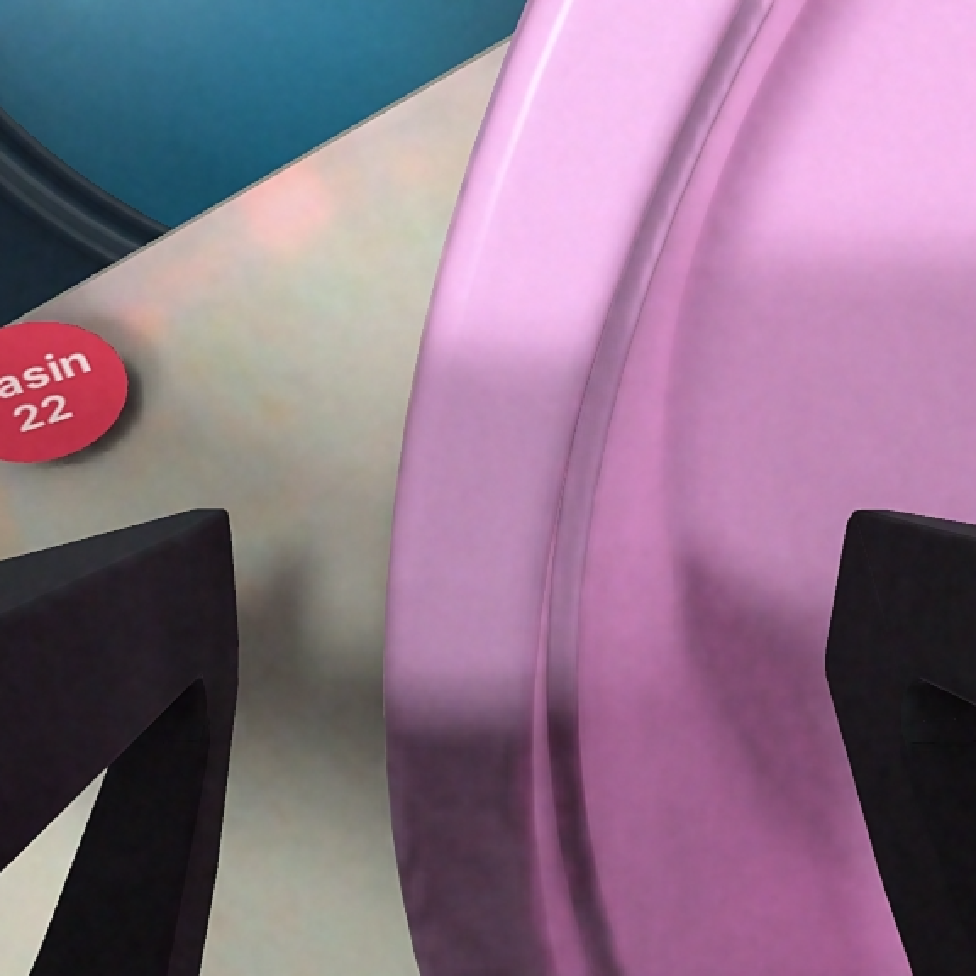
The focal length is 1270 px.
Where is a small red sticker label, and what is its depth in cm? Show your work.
Position in the image: (24, 375)
Endpoints: (33, 321), (33, 462)
Apparent span = 462 - 321 = 141 px
Physical span ≈ 1.9 cm
Distance from the camera = focal length * physical span / apparent span = 1270 * 1.9 / 141 = 17.1 cm
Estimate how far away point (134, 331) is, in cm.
16.7
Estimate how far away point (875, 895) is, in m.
0.177
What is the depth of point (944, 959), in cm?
7.9
